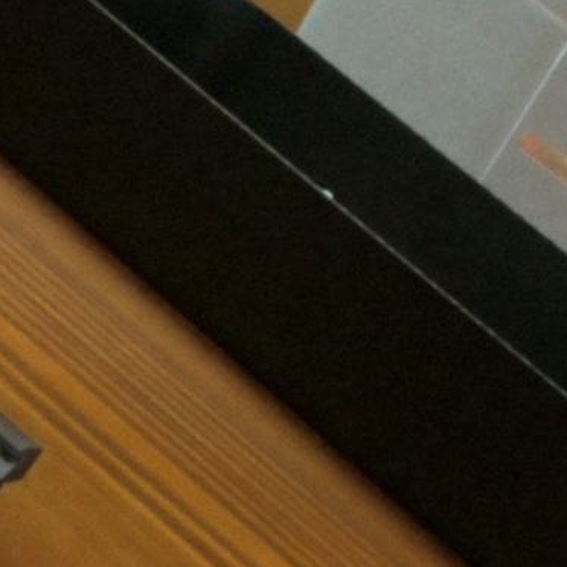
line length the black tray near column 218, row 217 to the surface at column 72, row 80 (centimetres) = 5.3
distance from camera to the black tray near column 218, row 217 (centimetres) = 74.2
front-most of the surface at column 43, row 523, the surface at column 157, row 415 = surface at column 43, row 523
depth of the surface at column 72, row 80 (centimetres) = 76.4
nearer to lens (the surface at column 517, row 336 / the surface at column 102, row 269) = surface at column 102, row 269
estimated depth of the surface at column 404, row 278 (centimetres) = 71.5
